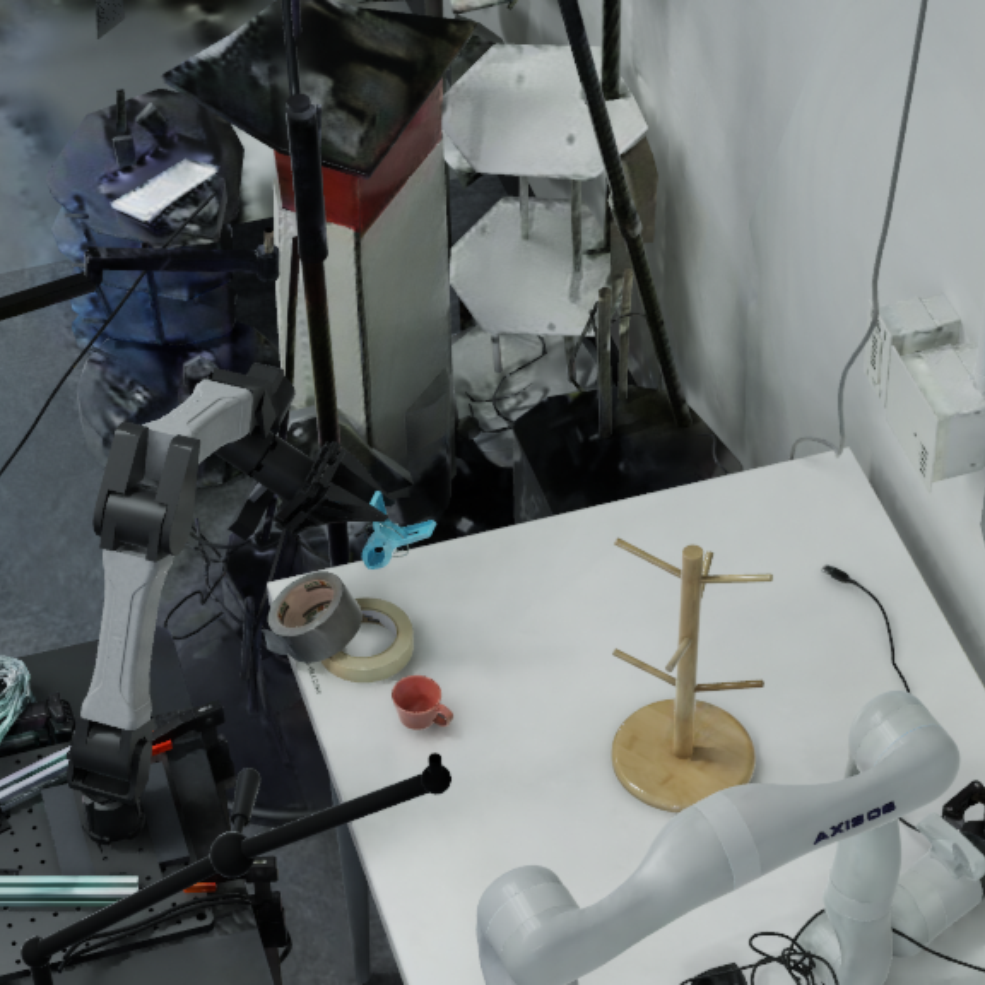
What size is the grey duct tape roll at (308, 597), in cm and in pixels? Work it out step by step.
True span ~ 11.9 cm
Opposite edges: (269, 649), (350, 592)
Span in pixels = sqrt((350 - 269)**2 + (649 - 592)**2) = 99 px
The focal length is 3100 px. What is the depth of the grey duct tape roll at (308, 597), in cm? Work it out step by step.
Depth = focal length * true span / span in pixels = 3100 * 11.9 / 99 = 372.6 cm
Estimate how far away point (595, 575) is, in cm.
378.0
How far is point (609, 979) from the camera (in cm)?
336.1
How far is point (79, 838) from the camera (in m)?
3.433
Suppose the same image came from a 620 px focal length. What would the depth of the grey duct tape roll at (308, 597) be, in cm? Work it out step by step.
Depth = focal length * true span / span in pixels = 620 * 11.9 / 99 = 74.5 cm
